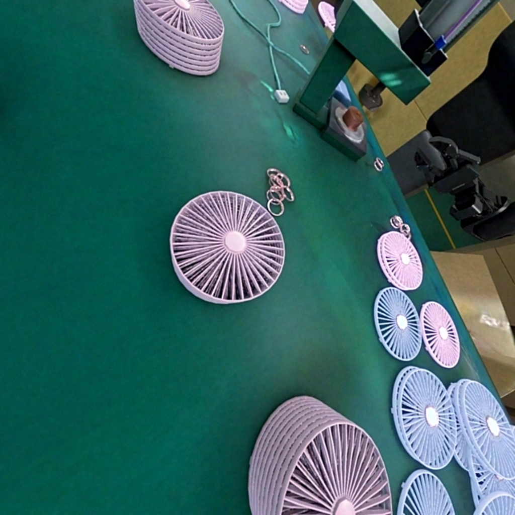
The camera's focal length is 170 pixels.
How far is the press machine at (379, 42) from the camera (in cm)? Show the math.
Actual size ≈ 21.0 cm
Edges: (339, 9), (429, 84)
Size in pixels = √((429 − 339)² + (84 − 9)²) = 117 px
Distance = focal length × actual size / size in pixels = 170 × 21.0 / 117 = 30.5 cm
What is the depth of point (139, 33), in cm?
30.4
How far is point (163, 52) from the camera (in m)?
0.295
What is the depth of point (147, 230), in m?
0.225
